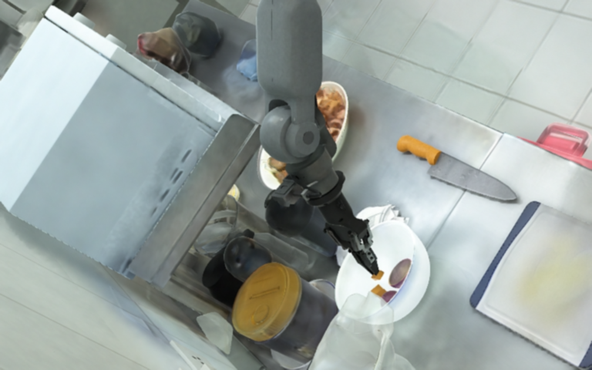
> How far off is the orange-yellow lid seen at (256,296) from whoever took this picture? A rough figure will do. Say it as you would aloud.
Seven feet
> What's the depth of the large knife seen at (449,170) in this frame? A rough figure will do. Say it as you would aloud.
Seven feet
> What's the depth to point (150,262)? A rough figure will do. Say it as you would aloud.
Seven feet
